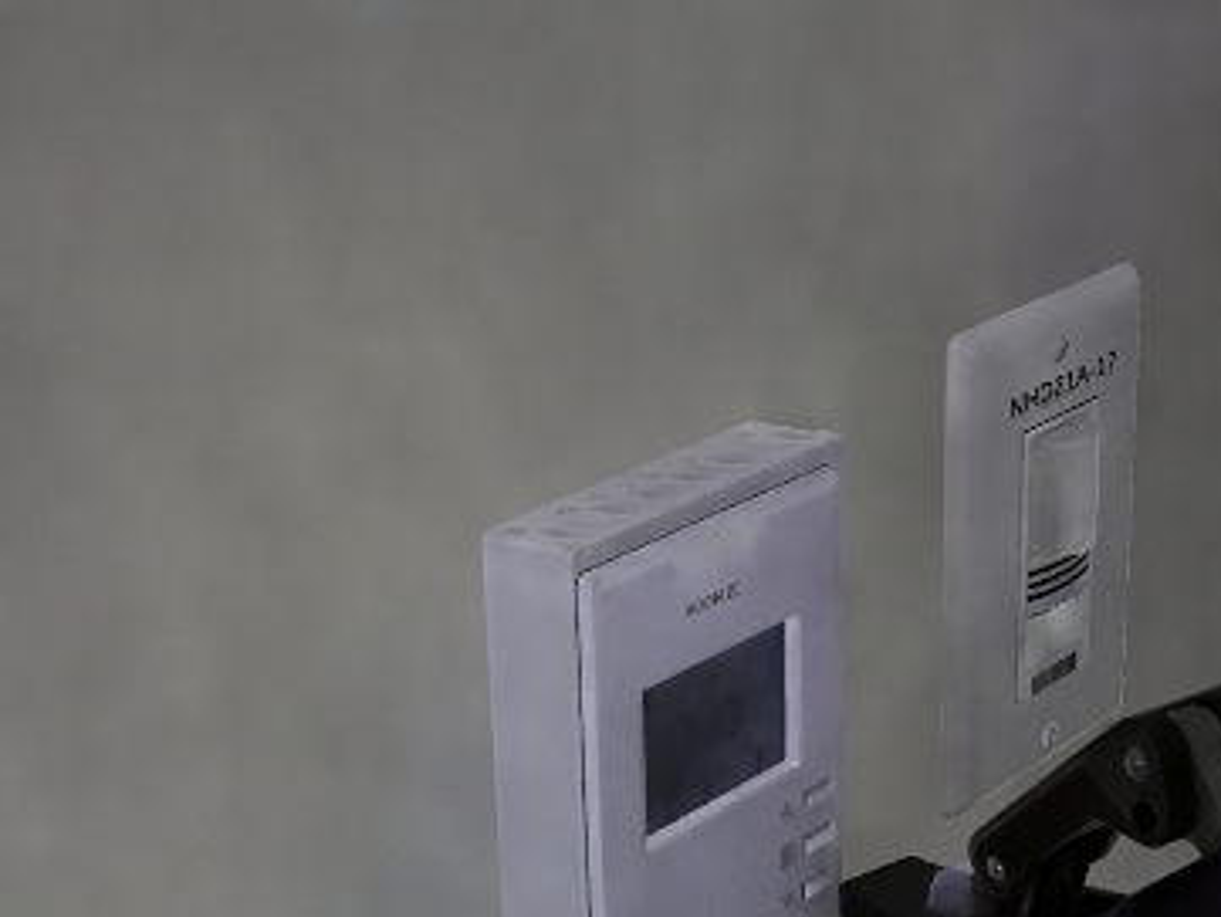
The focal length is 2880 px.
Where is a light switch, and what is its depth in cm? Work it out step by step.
Position in the image: (1012, 516)
Edges: (1025, 770), (1045, 294)
Size in the image = √((1045 − 1025)² + (770 − 294)²) = 476 px
Actual size ≈ 11.5 cm
Depth = focal length × actual size / size in the image = 2880 × 11.5 / 476 = 69.6 cm
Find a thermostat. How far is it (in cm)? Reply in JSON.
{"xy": [654, 888], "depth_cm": 55.0}
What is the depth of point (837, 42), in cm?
56.8
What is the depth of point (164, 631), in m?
0.462
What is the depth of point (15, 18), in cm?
40.8
